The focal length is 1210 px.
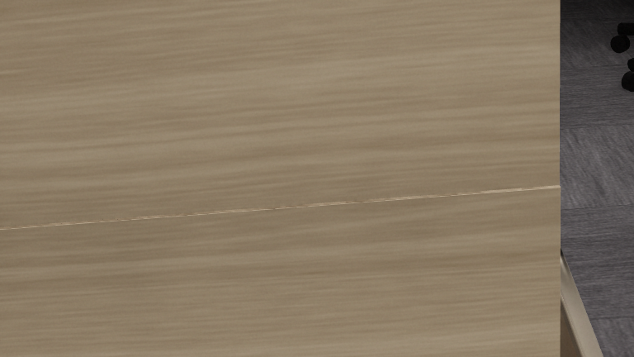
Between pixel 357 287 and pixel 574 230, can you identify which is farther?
pixel 574 230

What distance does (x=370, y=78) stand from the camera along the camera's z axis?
1.943ft

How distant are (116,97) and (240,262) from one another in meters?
0.11

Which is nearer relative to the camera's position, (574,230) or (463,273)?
(463,273)

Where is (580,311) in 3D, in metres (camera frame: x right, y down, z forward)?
(0.175, 0.089, 0.803)

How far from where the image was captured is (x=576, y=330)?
0.79 m

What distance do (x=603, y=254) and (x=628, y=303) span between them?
211mm

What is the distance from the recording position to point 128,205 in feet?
2.02

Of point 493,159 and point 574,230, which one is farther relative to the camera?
point 574,230

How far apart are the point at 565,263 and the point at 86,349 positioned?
37.0 cm

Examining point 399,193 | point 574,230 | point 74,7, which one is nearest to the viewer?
point 74,7

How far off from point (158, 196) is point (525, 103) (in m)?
0.19

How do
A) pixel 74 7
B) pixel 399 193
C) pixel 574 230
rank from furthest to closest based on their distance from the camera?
pixel 574 230 → pixel 399 193 → pixel 74 7

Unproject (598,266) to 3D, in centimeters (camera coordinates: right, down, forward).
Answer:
(58.3, 18.2, 250.1)

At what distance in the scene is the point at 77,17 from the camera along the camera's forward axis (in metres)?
0.58

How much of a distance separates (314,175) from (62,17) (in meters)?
0.15

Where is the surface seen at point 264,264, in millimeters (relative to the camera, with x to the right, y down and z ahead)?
(-27, 45, 628)

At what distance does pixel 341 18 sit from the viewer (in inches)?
22.84

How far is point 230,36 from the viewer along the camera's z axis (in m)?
0.58

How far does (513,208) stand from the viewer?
2.025 ft

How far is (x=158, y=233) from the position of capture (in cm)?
62.0

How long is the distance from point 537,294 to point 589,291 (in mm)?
1829

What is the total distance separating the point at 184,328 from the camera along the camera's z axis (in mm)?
642
